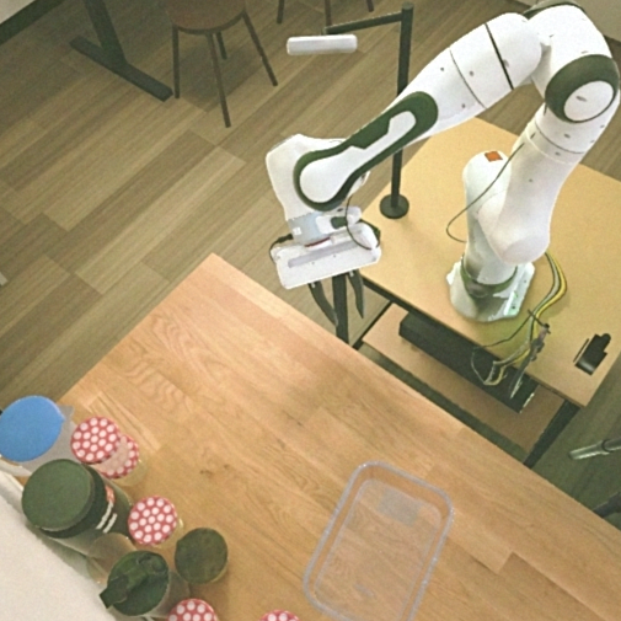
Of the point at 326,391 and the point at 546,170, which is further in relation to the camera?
the point at 326,391

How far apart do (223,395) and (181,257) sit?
143.2 cm

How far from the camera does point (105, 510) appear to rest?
1.054 m

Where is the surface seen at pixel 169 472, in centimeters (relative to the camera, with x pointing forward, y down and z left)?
(125.6, 32.1, 28.0)

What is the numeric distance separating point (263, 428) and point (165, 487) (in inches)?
8.76

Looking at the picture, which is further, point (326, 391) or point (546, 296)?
point (546, 296)

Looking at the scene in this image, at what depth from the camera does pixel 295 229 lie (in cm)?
117.4

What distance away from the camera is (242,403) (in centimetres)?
132.0

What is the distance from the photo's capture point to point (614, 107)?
1.041 metres

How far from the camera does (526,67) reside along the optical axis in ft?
3.122

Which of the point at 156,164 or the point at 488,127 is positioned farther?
the point at 156,164

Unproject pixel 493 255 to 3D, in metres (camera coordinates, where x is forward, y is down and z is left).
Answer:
(1.343, -0.115, -0.382)

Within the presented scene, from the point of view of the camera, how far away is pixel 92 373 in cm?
138.1

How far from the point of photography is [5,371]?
8.036 feet

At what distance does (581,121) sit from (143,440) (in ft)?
3.217

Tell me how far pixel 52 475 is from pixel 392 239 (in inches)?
39.69

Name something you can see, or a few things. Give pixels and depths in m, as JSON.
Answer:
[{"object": "clear plastic container", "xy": [376, 550], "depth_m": 1.151}, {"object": "green yogurt cup", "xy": [205, 556], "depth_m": 1.090}]

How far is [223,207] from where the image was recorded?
9.129ft
